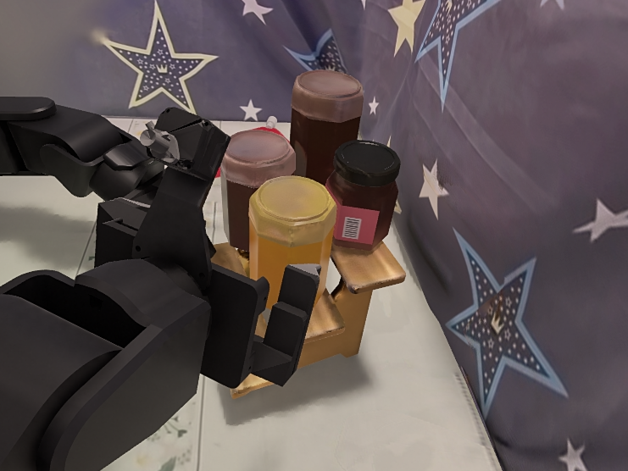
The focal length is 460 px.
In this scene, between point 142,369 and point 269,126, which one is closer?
point 142,369

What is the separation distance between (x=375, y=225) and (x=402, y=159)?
24.6 cm

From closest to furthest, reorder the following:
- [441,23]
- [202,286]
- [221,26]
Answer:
[202,286]
[441,23]
[221,26]

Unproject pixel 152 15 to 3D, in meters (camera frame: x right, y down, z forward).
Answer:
(-0.271, -0.370, 0.781)

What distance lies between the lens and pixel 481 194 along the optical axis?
0.439 meters

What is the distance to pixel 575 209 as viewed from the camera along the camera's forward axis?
32.2 cm

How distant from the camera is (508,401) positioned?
17.03 inches

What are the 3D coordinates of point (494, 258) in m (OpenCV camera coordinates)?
(0.182, 0.023, 0.453)

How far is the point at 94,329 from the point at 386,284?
249mm

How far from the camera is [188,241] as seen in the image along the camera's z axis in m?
0.233

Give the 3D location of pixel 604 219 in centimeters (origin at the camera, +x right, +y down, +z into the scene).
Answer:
(19.5, -1.1, 29.6)

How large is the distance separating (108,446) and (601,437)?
313mm

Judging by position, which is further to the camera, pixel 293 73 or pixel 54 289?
pixel 293 73

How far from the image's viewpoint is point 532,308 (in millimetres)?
403

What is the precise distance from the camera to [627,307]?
288 millimetres

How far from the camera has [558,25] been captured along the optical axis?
11.39 inches

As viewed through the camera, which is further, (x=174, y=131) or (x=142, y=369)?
(x=174, y=131)

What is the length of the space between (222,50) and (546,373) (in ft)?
2.431

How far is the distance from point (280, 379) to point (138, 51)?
0.742 m

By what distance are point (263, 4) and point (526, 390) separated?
2.306ft

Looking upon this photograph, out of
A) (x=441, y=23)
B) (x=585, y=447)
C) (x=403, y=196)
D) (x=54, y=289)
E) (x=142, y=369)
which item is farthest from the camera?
(x=403, y=196)

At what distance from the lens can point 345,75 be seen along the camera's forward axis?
0.451m

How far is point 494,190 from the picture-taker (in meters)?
0.421
